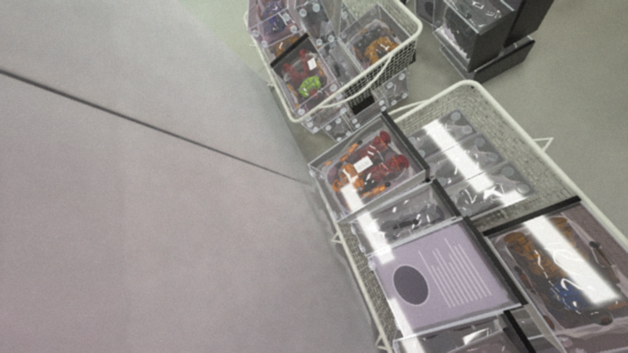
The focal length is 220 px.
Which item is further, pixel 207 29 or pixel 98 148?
pixel 207 29

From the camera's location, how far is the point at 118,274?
9.2 centimetres

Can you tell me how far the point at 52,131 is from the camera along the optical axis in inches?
3.96

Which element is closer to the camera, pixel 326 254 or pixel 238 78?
pixel 326 254

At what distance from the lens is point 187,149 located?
16.8 cm

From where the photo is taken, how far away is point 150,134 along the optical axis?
14.6 cm

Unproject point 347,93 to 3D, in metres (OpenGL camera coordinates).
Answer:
(0.058, 0.145, -0.380)

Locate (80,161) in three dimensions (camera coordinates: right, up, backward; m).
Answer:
(-0.111, 0.007, -0.103)

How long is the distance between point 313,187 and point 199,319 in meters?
0.28

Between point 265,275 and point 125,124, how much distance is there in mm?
136

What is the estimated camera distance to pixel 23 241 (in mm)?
75

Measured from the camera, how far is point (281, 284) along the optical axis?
173mm

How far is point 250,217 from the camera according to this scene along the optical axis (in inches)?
7.34

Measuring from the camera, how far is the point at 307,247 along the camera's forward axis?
0.791ft

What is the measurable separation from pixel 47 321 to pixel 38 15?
166 millimetres

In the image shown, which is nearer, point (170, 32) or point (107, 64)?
point (107, 64)

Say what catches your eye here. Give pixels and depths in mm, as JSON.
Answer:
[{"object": "white wire basket", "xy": [401, 46], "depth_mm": 319}, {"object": "case", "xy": [405, 214], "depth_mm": 255}]

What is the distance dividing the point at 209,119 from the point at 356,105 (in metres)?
0.29
